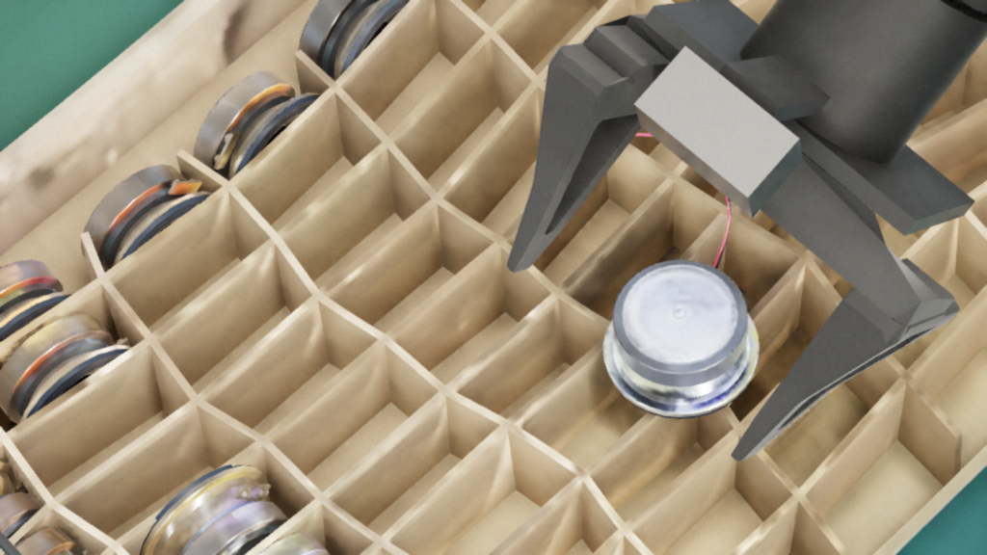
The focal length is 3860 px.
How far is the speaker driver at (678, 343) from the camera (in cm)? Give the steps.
Physical size ≈ 5.4 cm
Endpoints: (653, 265), (703, 416)
Apparent size = √((703 - 653)² + (416 - 265)²) = 159 px
Depth = focal length · physical size / apparent size = 3860 · 5.4 / 159 = 131.1 cm
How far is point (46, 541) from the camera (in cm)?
128.6
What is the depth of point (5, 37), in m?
1.45
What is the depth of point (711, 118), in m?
1.07
